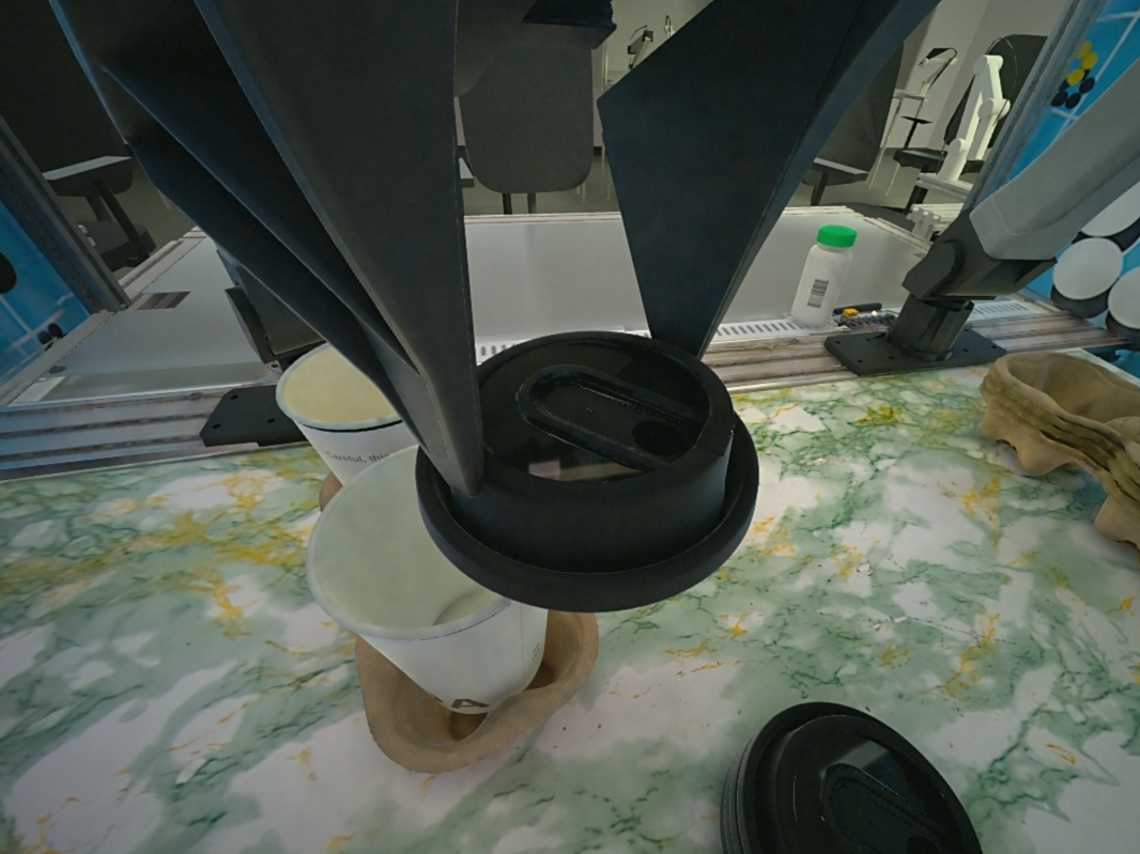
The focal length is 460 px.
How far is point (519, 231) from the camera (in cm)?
79.5
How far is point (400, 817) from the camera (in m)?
0.206
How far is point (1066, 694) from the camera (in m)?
0.258
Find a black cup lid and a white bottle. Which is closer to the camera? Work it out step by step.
Black cup lid: at (571, 468), depth ≈ 10.1 cm
White bottle: at (816, 270), depth ≈ 53.5 cm
Depths: 10.1 < 53.5
Answer: black cup lid
